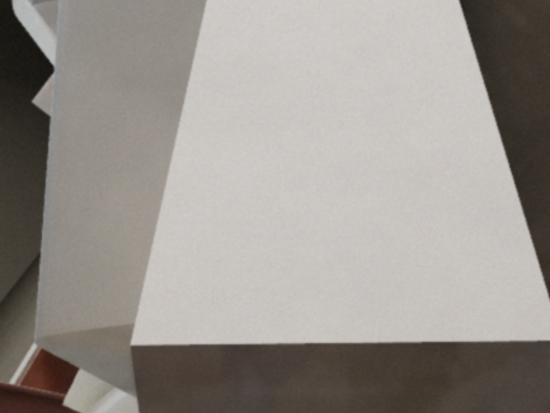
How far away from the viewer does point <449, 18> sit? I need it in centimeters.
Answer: approximately 12.2 cm
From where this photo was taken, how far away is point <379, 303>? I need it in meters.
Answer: approximately 0.078 m
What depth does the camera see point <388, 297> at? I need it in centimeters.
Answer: approximately 7.8 cm
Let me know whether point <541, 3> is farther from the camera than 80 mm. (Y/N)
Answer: Y
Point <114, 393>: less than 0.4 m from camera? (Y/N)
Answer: N
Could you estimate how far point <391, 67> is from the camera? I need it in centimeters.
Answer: approximately 11.1 cm
